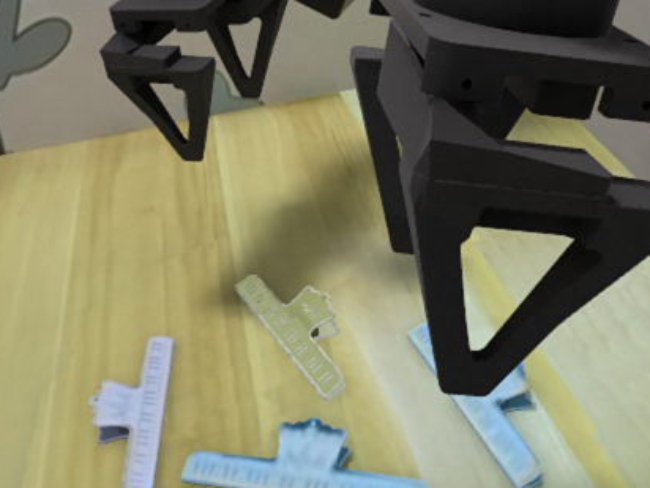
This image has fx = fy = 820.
Input: What is the distance between the camera and the blue bag clip located at (521, 465) in inches?
Output: About 17.8 inches
Input: Depth to the lilac bag clip located at (130, 405), please. (Unit: inches)
Output: About 20.4 inches
Input: Let me know whether the surface at (147, 7) is farther from the camera than 30 inches. Return a boolean.
Output: False
